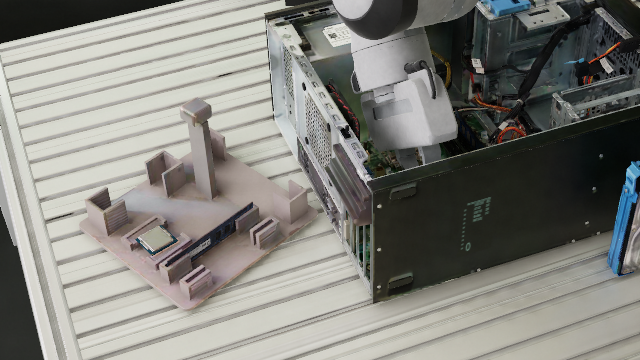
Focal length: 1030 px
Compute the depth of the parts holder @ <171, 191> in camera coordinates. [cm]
The camera is 130 cm from the parts holder @ <171, 191>.

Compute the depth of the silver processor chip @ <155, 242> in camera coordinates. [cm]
The camera is 123 cm from the silver processor chip @ <155, 242>.

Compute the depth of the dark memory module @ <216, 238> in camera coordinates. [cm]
The camera is 123 cm from the dark memory module @ <216, 238>.

